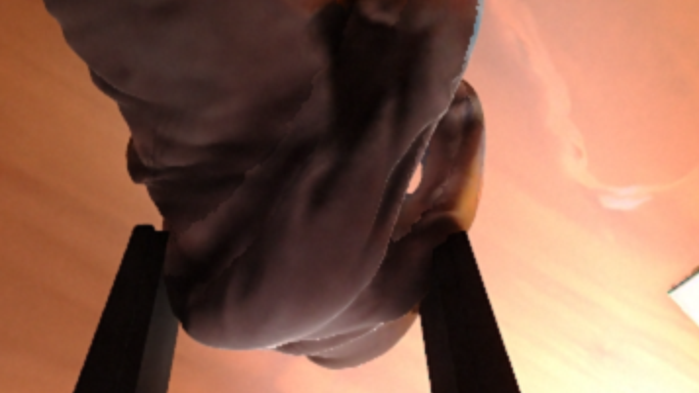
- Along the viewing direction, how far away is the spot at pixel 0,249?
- 21.6 cm.
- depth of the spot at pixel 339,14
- 11.4 cm.
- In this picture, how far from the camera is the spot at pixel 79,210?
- 21.5 cm.
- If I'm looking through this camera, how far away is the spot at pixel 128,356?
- 11.1 cm.
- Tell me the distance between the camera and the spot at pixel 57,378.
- 25.0 cm.
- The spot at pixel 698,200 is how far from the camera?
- 27.4 cm.
